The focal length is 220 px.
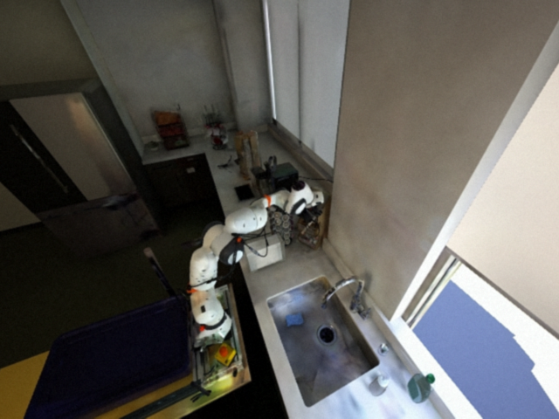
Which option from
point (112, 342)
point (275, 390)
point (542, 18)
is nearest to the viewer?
point (542, 18)

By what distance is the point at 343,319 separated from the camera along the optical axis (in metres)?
1.393

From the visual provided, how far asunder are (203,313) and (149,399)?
1.824 feet

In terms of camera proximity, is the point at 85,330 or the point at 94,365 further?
the point at 85,330

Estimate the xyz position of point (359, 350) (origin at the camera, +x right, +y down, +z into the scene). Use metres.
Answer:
(0.470, 0.824, 1.269)

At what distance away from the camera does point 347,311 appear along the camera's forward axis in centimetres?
129.6

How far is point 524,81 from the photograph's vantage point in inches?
16.32

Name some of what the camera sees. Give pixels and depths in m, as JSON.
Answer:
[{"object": "emergency stop button", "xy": [225, 358], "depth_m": 1.133}, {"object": "dish soap bottle", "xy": [421, 393], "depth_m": 0.874}, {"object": "storage tub lid", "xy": [71, 381], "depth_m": 1.040}, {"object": "cup stand", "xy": [237, 139], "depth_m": 2.215}, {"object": "faucet spout", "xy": [351, 279], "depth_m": 1.023}, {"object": "clear rectangular container", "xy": [250, 259], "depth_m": 1.457}]

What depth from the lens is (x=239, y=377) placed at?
1144 mm

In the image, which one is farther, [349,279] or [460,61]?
[349,279]

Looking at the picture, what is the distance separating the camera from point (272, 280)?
4.864 feet

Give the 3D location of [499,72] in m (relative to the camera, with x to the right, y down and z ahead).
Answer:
(0.475, -0.295, 0.448)

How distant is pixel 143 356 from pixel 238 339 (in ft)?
1.481

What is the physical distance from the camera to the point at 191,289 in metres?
1.068

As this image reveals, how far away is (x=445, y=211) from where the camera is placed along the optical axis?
653 mm

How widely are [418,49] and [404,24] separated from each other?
0.089 metres

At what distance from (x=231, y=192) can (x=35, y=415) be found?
173.8cm

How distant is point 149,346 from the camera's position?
1123 mm
